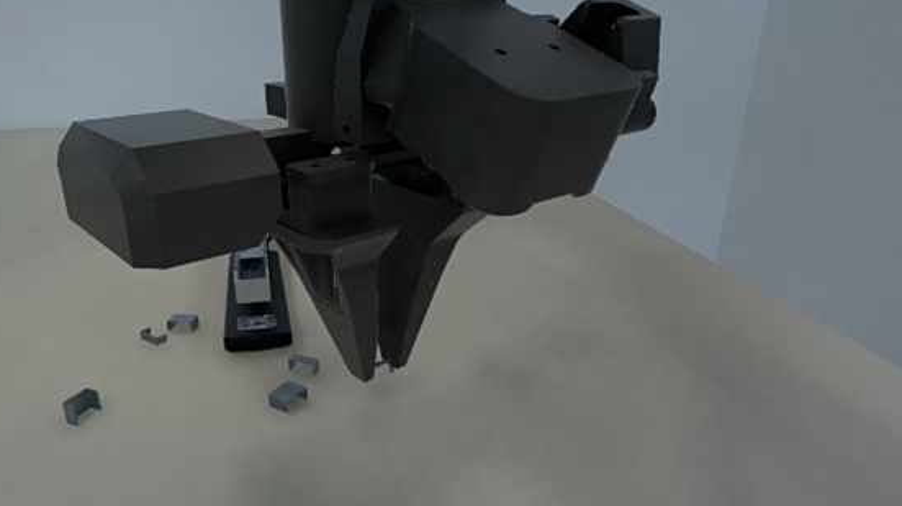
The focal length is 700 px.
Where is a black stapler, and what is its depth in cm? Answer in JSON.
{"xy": [248, 284], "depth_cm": 32.3}
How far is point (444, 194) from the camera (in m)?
0.241
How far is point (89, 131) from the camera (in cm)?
18.2
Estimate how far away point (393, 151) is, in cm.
21.8
